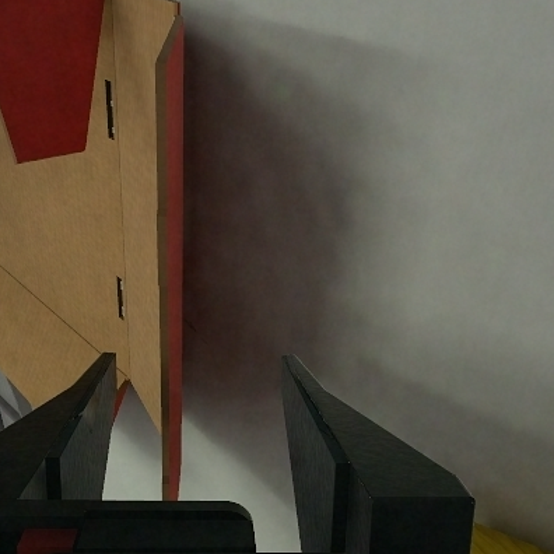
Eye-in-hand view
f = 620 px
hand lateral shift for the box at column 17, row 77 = Left: 6.2 cm.
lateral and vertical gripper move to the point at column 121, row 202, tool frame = Left: 3.6 cm / up: 4.8 cm.
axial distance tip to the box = 4.3 cm.
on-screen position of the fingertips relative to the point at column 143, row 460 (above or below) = Above.
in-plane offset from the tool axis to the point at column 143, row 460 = Left: 3.5 cm / down: 11.2 cm.
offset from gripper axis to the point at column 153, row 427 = Left: 2.7 cm / down: 8.1 cm.
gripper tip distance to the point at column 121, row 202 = 12.0 cm.
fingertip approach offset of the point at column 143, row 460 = 15.9 cm.
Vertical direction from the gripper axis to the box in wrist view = Up.
